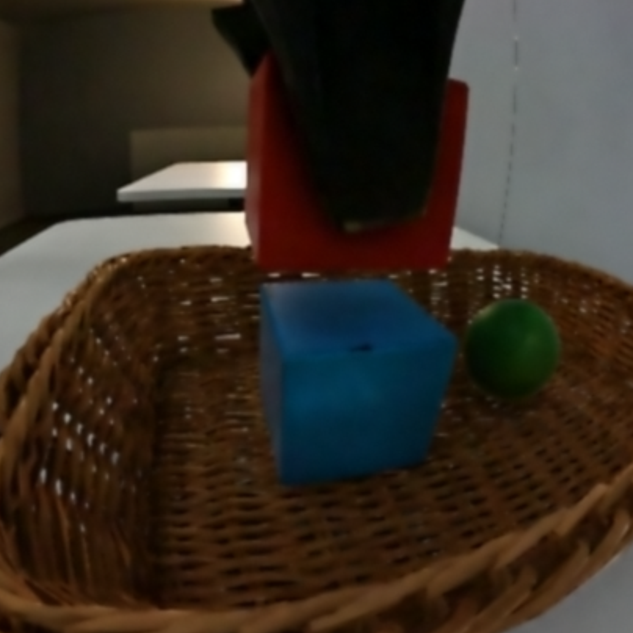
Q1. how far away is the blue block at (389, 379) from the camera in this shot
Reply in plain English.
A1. Approximately 101mm.

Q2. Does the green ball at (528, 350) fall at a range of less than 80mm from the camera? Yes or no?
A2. No.

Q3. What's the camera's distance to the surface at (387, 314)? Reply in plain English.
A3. The depth is 115mm.

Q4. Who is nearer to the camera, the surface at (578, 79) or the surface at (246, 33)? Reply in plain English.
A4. the surface at (246, 33)

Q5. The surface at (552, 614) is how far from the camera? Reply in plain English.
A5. 79mm or so.

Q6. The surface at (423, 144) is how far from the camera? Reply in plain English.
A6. Roughly 71mm from the viewpoint.

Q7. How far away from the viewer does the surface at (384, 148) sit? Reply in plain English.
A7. Estimated at 70mm.

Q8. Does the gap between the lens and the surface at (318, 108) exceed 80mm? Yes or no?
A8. No.

